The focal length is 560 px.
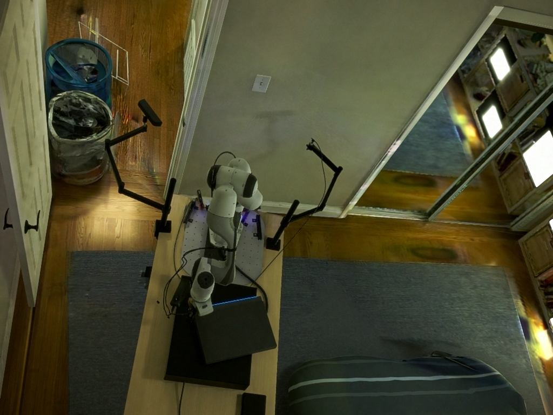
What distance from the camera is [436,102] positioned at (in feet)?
11.333

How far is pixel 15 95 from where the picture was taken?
7.114ft

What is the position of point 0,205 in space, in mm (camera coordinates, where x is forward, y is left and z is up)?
(2759, 1356, 12)

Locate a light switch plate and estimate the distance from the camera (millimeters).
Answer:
[262, 79], 3062 millimeters

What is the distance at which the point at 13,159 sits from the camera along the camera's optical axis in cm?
225.2

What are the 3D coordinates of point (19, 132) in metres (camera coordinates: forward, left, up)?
(2.327, 1.065, 0.312)

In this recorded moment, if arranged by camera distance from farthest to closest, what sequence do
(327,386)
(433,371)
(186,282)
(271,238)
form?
(433,371) > (327,386) > (271,238) > (186,282)

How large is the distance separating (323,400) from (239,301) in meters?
0.969

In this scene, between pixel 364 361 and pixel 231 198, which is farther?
pixel 364 361

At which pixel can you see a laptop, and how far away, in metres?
(215, 334), 2.554 metres

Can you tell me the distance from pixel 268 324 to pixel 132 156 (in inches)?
81.04

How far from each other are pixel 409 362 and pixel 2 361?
240.1 centimetres

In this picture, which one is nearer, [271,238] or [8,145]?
[8,145]

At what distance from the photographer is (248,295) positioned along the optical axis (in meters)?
2.735

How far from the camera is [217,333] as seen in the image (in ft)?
8.396

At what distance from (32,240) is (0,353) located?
2.163ft

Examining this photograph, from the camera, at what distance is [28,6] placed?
233.9 cm

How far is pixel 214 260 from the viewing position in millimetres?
2398

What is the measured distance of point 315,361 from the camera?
3440mm
